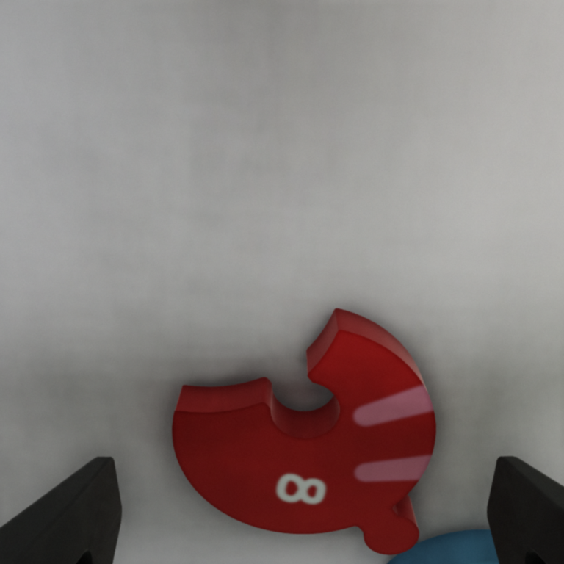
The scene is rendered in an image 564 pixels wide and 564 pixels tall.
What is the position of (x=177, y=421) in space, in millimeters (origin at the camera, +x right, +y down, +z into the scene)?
(-19, 26, 99)

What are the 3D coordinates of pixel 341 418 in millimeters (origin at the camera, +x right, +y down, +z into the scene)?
(11, 25, 98)

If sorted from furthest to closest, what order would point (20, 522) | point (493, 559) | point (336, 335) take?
point (493, 559) → point (336, 335) → point (20, 522)

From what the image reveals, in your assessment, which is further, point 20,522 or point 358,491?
point 358,491

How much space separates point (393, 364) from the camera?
9.3 centimetres

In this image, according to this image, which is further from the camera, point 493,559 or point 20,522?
point 493,559

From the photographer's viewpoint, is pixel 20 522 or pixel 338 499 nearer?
pixel 20 522

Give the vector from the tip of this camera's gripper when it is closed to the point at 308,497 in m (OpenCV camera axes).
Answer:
(0.001, 0.007, 0.010)

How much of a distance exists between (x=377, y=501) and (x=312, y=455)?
1.7 cm

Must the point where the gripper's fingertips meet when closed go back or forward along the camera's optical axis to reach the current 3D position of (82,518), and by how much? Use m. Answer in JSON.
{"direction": "back", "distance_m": 0.018}

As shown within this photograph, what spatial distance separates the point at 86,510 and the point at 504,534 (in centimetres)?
6.8

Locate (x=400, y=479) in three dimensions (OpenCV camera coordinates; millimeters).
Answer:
(23, 38, 104)

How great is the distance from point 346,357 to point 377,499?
34mm

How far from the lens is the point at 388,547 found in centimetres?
11.2

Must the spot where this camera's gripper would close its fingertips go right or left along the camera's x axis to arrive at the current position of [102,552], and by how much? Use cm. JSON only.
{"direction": "left", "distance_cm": 3.3}

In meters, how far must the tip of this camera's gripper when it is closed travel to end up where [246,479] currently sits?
0.014

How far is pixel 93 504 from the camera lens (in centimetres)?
8.3

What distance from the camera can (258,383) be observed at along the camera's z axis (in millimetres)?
103

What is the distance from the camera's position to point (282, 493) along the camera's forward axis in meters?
0.106

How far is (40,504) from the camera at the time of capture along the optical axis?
74 millimetres

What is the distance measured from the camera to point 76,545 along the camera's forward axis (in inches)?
3.02

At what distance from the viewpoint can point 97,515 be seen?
0.085m

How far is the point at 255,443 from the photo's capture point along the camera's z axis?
3.97 inches

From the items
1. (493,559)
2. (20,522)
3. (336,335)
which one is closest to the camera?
(20,522)

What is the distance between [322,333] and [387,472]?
1.20 inches

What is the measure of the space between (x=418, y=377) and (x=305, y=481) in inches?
1.23
